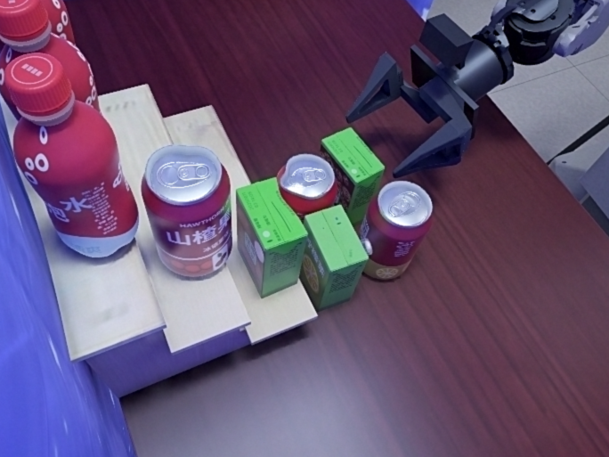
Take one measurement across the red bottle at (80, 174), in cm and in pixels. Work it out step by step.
True span ≈ 5.3 cm
Opposite edges: (34, 189), (120, 162)
Span in pixels = √((120 - 34)² + (189 - 162)²) = 90 px
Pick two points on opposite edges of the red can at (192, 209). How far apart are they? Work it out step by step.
True span ≈ 6.3 cm
Opposite edges: (146, 212), (231, 208)
Span in pixels = √((231 - 146)² + (212 - 208)²) = 85 px
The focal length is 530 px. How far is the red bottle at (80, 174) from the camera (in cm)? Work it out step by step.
Depth = focal length × true span / span in pixels = 530 × 5.3 / 90 = 31.2 cm
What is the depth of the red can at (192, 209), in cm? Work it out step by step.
Depth = focal length × true span / span in pixels = 530 × 6.3 / 85 = 39.3 cm
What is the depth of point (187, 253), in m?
0.420
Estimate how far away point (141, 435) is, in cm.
50.3
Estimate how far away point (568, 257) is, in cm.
64.3
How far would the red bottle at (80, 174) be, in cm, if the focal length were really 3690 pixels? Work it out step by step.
Depth = focal length × true span / span in pixels = 3690 × 5.3 / 90 = 217.3 cm
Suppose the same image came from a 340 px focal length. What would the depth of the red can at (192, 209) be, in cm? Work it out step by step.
Depth = focal length × true span / span in pixels = 340 × 6.3 / 85 = 25.2 cm
